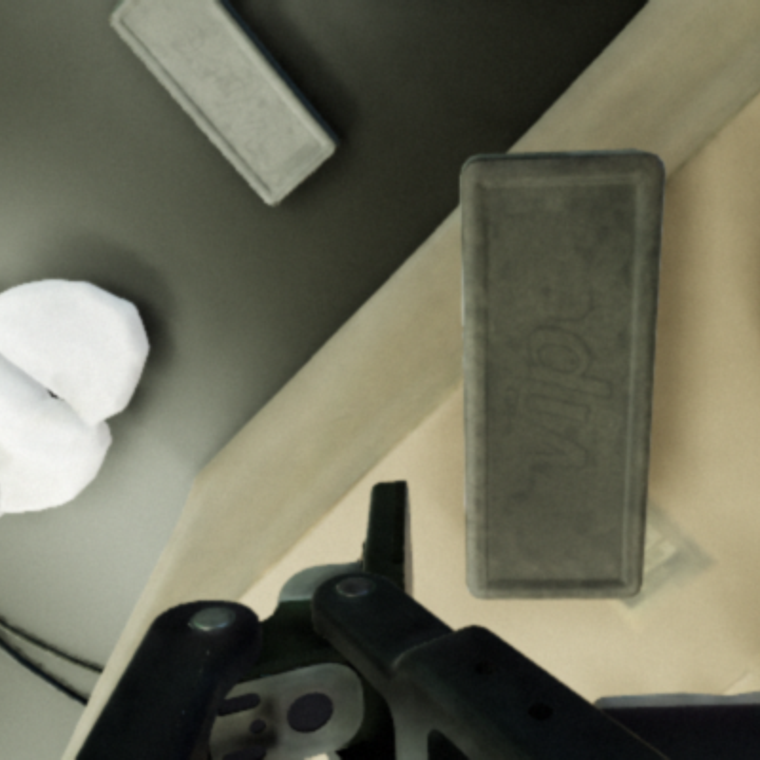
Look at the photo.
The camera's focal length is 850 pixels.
Does the spot at pixel (745, 189) appear on the left or right relative to the tool tip?
right
Is the dark block at pixel (536, 439) less than 5 cm away from the gripper tips or not?
no
To get the tool pointing straight at the spot at pixel (190, 177), which way do I go and by how much? Roughly is fine.
17 cm to the left; 4 cm up
What distance along the pointing axis separates the jaws from the spot at pixel (190, 177)? Roughly is fine.
35 cm
Is moving up or moving down in the wrist cam view what aims the gripper at the spot at pixel (745, 189)?
up
how far ahead along the gripper direction is the spot at pixel (745, 189)
Roughly is fine.
8 cm
